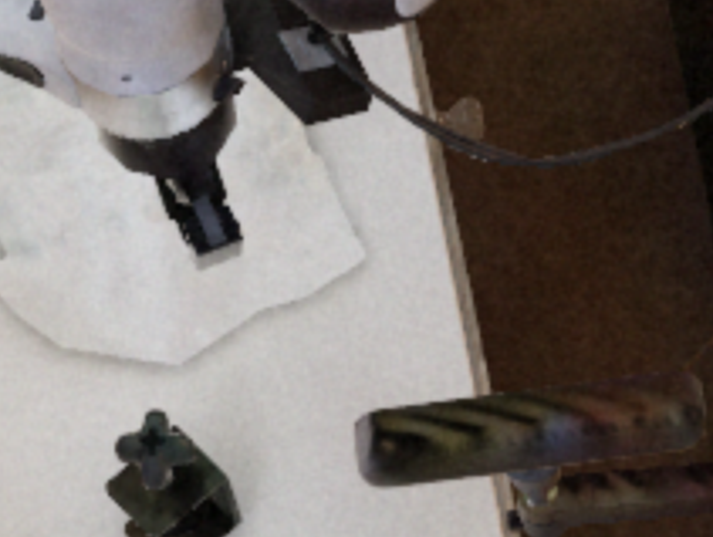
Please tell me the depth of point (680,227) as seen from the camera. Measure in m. Approximately 2.80 metres.
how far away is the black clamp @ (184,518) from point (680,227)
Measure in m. Approximately 1.15 metres.
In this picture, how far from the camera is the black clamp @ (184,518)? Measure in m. Approximately 1.73 metres.
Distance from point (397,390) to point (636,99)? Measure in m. Approximately 1.10 metres.
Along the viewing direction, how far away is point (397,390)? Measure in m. Approximately 1.80 metres.
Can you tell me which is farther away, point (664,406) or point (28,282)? Point (28,282).
